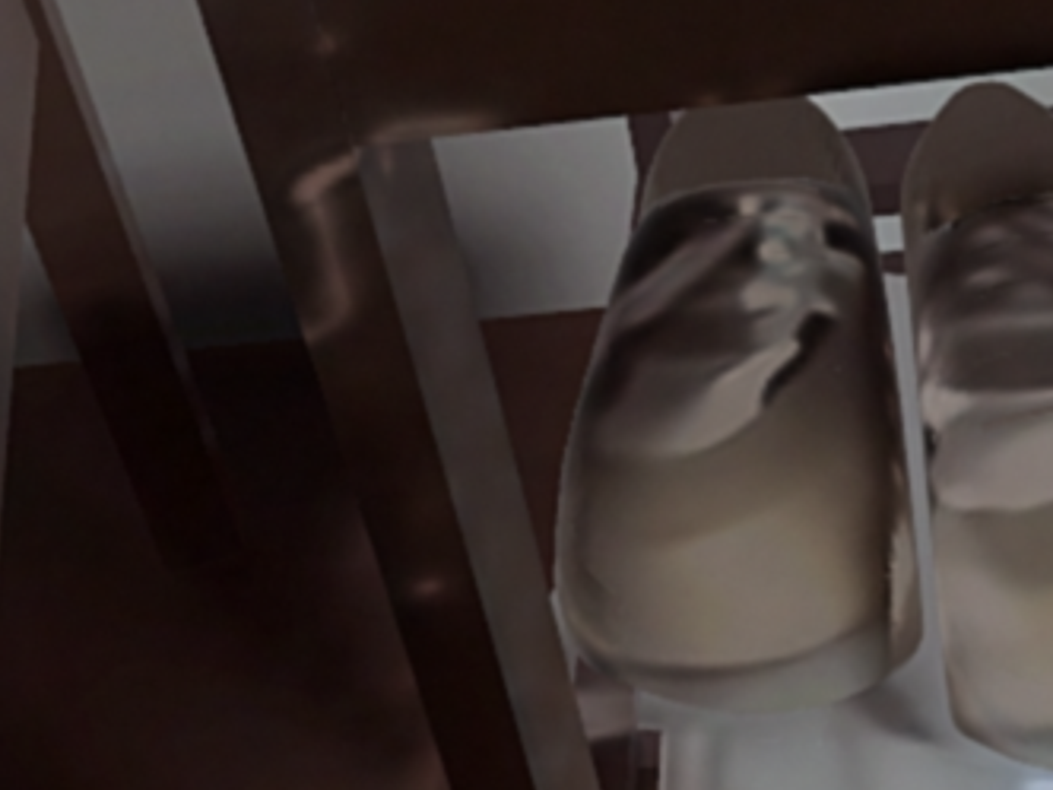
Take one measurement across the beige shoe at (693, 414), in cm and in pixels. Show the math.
Physical size ~ 9.8 cm
Edges: (571, 427), (900, 393)
Apparent size = sqrt((900 - 571)**2 + (427 - 393)**2) = 331 px
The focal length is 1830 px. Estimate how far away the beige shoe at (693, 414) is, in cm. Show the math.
Distance from the camera = focal length * physical size / apparent size = 1830 * 9.8 / 331 = 54.2 cm
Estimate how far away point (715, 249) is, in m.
0.558
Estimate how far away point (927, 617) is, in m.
0.550
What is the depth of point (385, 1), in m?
0.296
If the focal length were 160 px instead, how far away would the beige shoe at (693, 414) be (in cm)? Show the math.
Distance from the camera = focal length * physical size / apparent size = 160 * 9.8 / 331 = 4.7 cm
